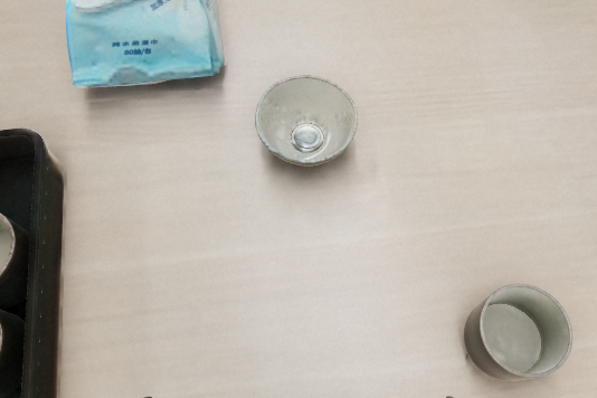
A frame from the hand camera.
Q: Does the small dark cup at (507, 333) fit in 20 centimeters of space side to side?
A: yes
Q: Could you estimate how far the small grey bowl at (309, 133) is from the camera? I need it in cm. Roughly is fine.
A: 37 centimeters
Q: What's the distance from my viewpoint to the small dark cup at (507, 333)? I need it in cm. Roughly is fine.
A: 32 centimeters
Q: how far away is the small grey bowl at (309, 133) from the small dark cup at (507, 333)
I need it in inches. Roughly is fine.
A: 8 inches
